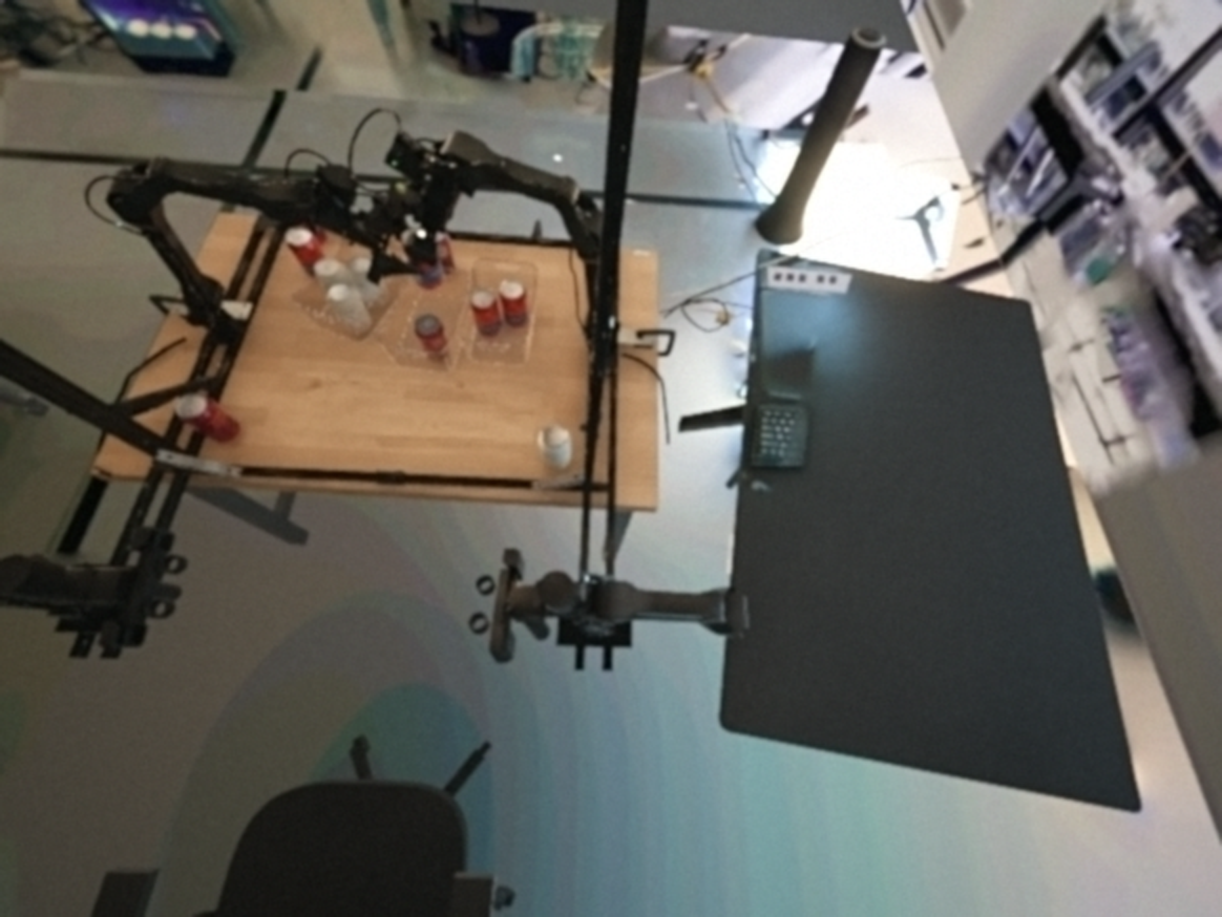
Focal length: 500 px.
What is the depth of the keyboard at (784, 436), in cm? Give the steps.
Actual size ≈ 12.6 cm
Edge pixels: (752, 433), (805, 438)
Size in the image = sqrt((805 - 752)^2 + (438 - 433)^2) = 53 px
Distance = focal length * actual size / size in the image = 500 * 12.6 / 53 = 118.9 cm
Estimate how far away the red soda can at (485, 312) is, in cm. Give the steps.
Actual size ≈ 12.4 cm
Edge pixels: (480, 288), (491, 339)
Size in the image = sqrt((491 - 480)^2 + (339 - 288)^2) = 52 px
Distance = focal length * actual size / size in the image = 500 * 12.4 / 52 = 119.2 cm
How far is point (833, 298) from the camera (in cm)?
138.3
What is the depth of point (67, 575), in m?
0.78
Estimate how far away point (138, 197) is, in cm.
85.0
